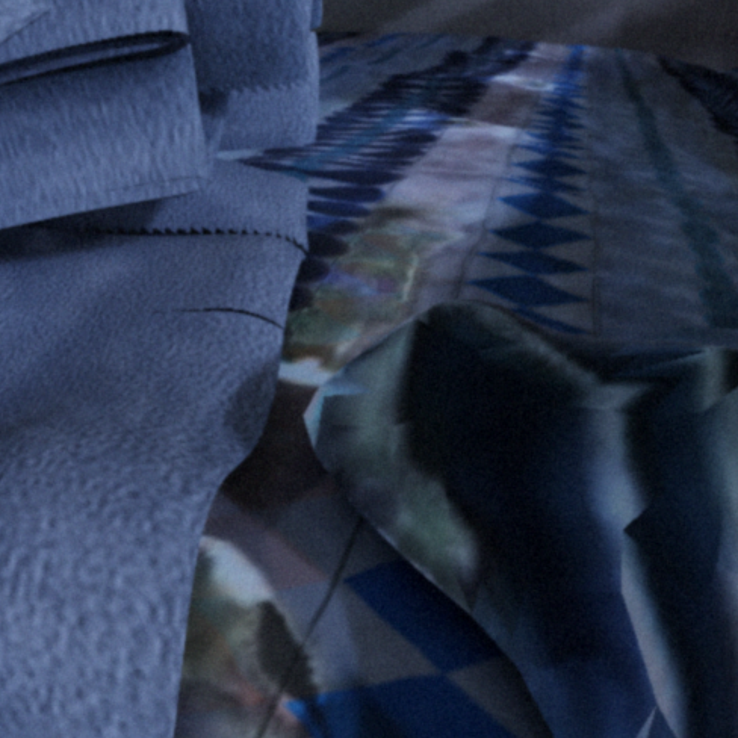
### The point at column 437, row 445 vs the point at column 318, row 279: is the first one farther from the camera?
Nope

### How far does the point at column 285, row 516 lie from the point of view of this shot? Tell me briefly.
The depth of the point at column 285, row 516 is 0.110m.

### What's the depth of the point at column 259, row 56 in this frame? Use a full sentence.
The scene depth at the point at column 259, row 56 is 0.154m.

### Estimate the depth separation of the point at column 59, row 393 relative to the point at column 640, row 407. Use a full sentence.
The point at column 59, row 393 is farther from the camera than the point at column 640, row 407 by 0.055m.

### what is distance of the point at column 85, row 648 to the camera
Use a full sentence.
Looking through the camera, the point at column 85, row 648 is about 0.062m away.

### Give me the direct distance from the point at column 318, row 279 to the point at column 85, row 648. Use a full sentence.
The distance separating the point at column 318, row 279 and the point at column 85, row 648 is roughly 0.154m.

